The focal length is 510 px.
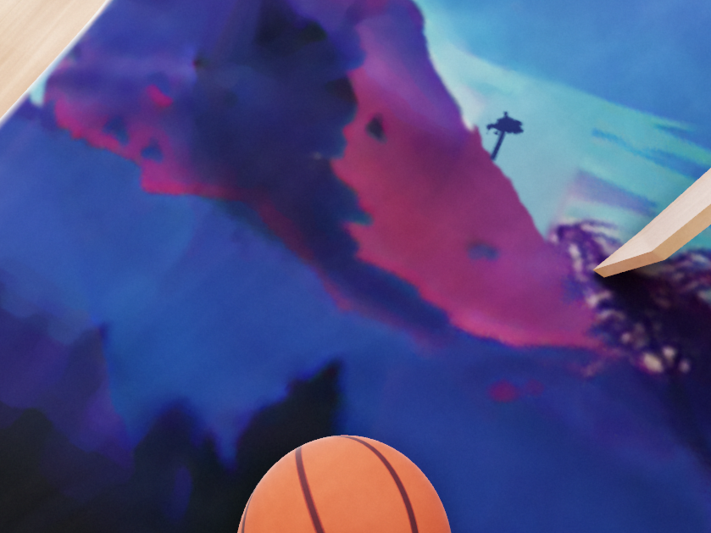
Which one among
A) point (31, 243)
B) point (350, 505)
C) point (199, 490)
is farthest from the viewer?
point (31, 243)

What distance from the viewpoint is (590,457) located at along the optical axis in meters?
0.18

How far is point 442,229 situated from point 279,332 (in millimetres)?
78

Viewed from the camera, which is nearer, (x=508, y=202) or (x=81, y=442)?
(x=81, y=442)

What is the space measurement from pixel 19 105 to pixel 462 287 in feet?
0.68

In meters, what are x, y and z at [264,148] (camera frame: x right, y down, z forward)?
(-0.039, -0.051, 0.219)

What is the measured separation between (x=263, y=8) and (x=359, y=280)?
0.467 feet

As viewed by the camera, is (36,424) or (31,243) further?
(31,243)

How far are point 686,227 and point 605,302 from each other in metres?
0.04

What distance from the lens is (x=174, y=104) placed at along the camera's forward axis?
225mm

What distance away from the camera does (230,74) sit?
0.756 feet

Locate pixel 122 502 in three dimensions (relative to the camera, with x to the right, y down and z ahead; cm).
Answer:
(-8.1, 8.2, 17.3)

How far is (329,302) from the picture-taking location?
7.79 inches

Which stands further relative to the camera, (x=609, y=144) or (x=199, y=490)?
(x=609, y=144)

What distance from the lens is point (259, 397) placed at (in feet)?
0.61

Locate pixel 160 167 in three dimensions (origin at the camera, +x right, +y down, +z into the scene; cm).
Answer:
(-8.3, -4.2, 21.5)

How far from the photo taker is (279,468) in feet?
0.46

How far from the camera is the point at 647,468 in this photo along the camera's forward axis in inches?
7.15

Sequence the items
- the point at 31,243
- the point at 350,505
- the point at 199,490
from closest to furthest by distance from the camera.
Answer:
the point at 350,505 < the point at 199,490 < the point at 31,243

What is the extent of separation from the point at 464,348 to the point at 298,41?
6.25 inches

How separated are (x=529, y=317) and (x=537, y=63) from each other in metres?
0.12

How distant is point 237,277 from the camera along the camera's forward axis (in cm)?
20.0

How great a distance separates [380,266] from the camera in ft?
0.67
